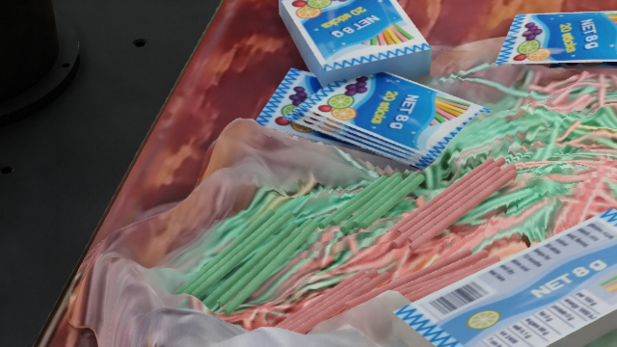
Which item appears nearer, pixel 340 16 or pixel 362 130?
pixel 362 130

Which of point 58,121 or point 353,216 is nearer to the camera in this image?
point 353,216

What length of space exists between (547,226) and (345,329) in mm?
145

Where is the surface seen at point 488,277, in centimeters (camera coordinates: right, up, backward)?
(7.4, -4.3, -55.0)

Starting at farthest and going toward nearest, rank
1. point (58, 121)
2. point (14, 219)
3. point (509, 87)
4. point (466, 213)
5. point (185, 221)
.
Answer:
1. point (58, 121)
2. point (14, 219)
3. point (509, 87)
4. point (185, 221)
5. point (466, 213)

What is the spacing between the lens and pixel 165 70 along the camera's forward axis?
3.825 ft

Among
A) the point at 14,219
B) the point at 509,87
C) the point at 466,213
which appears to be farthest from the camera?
the point at 14,219

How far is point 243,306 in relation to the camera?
62.9 centimetres

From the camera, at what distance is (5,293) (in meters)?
0.96

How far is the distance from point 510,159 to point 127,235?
0.666 ft

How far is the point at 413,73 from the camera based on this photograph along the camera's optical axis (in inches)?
31.88

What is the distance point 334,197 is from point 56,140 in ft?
1.49

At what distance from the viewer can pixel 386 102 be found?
771 mm

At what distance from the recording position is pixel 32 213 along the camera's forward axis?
3.371ft

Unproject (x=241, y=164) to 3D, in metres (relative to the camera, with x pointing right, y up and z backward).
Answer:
(-0.037, 0.005, -0.730)

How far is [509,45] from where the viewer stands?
2.706 ft

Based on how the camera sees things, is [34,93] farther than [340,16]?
Yes

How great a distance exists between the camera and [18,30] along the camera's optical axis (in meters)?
1.09

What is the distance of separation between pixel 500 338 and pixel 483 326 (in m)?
0.01

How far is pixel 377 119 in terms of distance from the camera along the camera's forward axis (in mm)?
757

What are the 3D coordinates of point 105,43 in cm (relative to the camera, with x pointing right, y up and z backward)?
(-18.2, 11.7, -119.8)

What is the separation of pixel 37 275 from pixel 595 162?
463 mm

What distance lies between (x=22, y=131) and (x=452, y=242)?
571 millimetres
